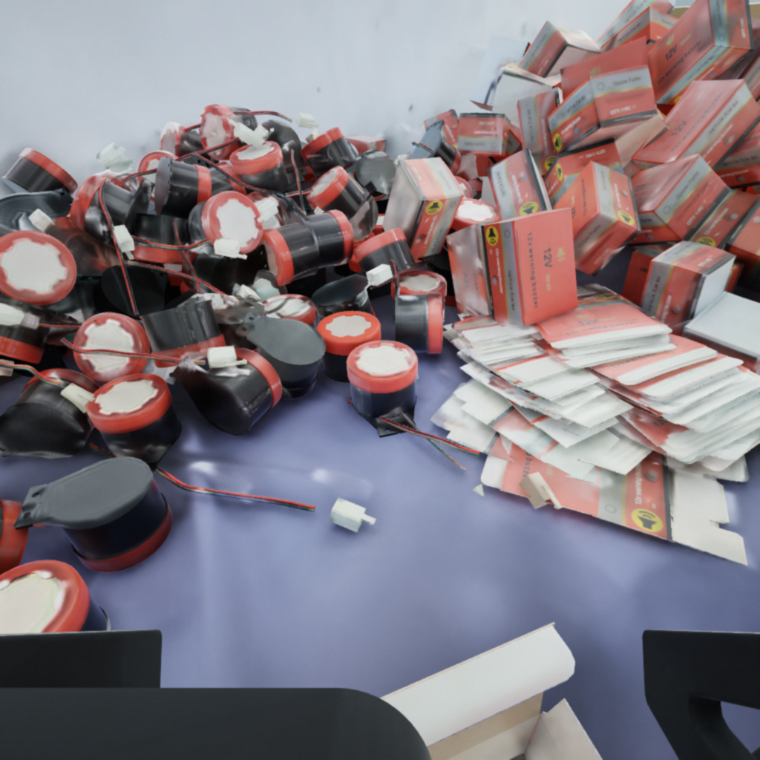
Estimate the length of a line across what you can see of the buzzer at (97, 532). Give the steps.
Actual size ≈ 6.0 cm
Opposite edges: (74, 472), (113, 572)
Size in the image = √((113 - 74)² + (572 - 472)²) = 107 px
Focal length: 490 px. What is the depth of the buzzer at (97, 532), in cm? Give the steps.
Depth = focal length · actual size / size in the image = 490 · 6.0 / 107 = 27.5 cm
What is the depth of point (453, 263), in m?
0.45
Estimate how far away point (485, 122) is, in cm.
58.0
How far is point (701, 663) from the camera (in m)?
0.08
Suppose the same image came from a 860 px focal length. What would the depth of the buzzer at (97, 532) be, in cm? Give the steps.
Depth = focal length · actual size / size in the image = 860 · 6.0 / 107 = 48.2 cm
